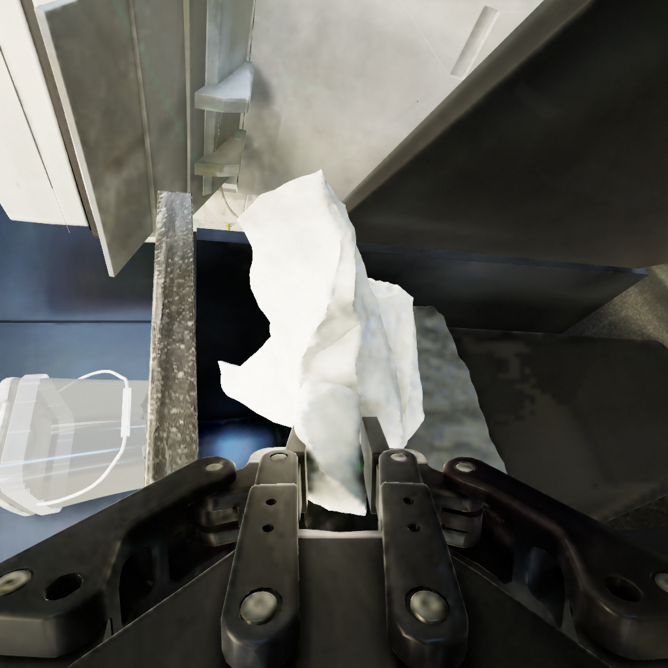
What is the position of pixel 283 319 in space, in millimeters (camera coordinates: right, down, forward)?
(-22, -6, 161)

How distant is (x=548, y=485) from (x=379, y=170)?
39.3 cm

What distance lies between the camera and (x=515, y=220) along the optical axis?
0.395 metres

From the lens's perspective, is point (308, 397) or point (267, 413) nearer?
point (308, 397)

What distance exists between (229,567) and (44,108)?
2.530 feet

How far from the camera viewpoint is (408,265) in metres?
0.520

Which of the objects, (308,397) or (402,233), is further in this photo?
(402,233)

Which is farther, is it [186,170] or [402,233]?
[186,170]

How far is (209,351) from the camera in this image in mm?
605

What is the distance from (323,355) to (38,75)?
68.8 centimetres

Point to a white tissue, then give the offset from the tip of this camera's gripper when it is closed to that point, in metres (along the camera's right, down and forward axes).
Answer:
[304, 267], offset (-0.012, -0.069, -0.028)

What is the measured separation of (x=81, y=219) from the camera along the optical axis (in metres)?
0.745

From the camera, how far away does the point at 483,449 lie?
390 mm

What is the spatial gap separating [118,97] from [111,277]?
0.770 m

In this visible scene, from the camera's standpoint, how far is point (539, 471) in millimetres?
424

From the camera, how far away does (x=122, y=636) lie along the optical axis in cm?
5.6

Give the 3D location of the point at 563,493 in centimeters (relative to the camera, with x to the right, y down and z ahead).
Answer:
(26.7, 18.5, 42.0)

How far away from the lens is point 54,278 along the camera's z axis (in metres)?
0.954
